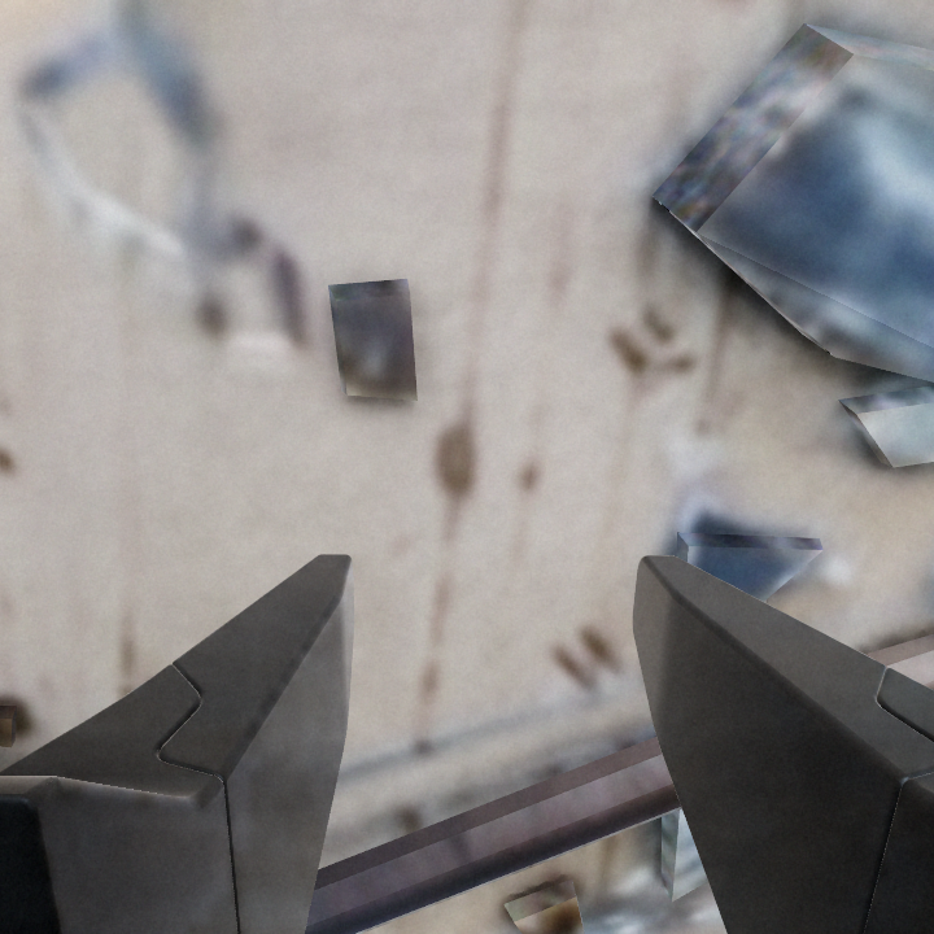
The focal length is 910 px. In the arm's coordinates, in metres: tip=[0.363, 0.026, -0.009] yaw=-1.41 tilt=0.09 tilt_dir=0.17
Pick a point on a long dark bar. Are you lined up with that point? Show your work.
Long dark bar: pixel (518, 836)
Going straight down, the gripper lands at: (463, 434)
Gap right in the picture: about 0.012 m
Gap up in the picture: about -0.082 m
Picture right, in the arm's axes = (cos(yaw), sin(yaw)) = (cos(-1.41), sin(-1.41)) = (0.160, -0.987)
Picture up, in the arm's axes = (-sin(yaw), cos(yaw)) = (0.987, 0.160)
Move = gap right * picture right + gap up * picture up = 0.012 * (0.160, -0.987) + (-0.082) * (0.987, 0.160) = (-0.079, -0.025) m
Goal = tip + move = (0.363, 0.026) + (-0.079, -0.025) = (0.284, 0.001) m
Length of the move = sqrt((-0.079)^2 + (-0.025)^2) = 0.083 m
Lined up (within 0.02 m)? 0.083 >= 0.02, so no
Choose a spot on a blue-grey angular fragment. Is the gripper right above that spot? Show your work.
Blue-grey angular fragment: pixel (834, 165)
Going straight down, the gripper lands at: (463, 434)
Gap right in the picture: about 0.060 m
Gap up in the picture: about 0.052 m
Picture right, in the arm's axes = (cos(yaw), sin(yaw)) = (cos(-1.41), sin(-1.41)) = (0.160, -0.987)
Picture up, in the arm's axes = (-sin(yaw), cos(yaw)) = (0.987, 0.160)
Move = gap right * picture right + gap up * picture up = 0.060 * (0.160, -0.987) + 0.052 * (0.987, 0.160) = (0.061, -0.051) m
Goal = tip + move = (0.363, 0.026) + (0.061, -0.051) = (0.424, -0.025) m
Length of the move = sqrt(0.061^2 + (-0.051)^2) = 0.080 m
Lined up (within 0.02 m)? 0.080 >= 0.02, so no
